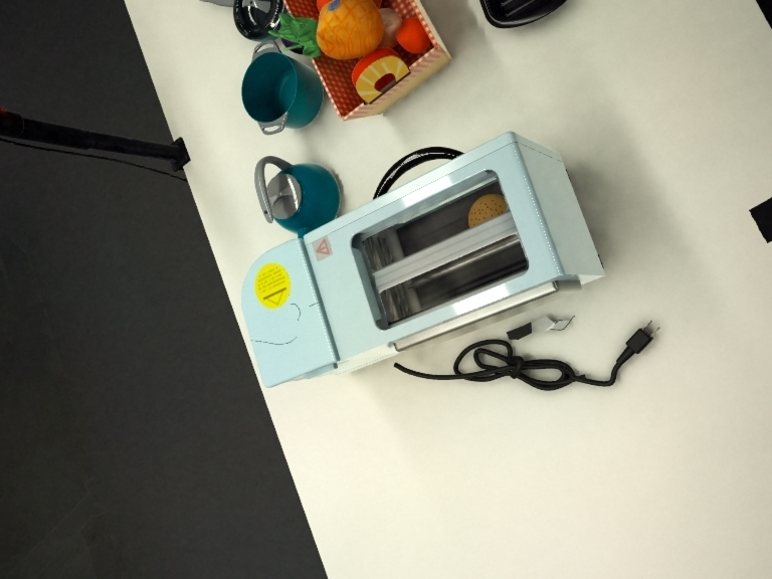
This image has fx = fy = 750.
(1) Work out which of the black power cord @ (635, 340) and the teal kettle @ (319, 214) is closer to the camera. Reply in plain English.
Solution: The black power cord, I think.
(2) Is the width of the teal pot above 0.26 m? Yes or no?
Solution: No
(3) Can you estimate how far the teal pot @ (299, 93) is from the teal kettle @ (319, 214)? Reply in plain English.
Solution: Looks like 0.188 m.
